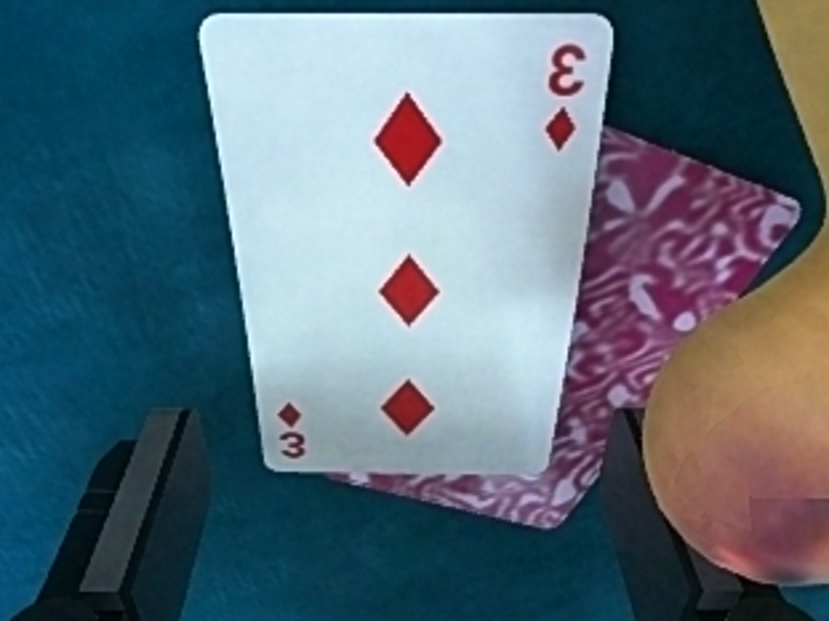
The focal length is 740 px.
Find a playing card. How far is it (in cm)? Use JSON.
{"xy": [478, 139], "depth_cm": 11.0}
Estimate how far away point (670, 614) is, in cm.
10.1
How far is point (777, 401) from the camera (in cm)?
4.0
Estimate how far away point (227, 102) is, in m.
0.108
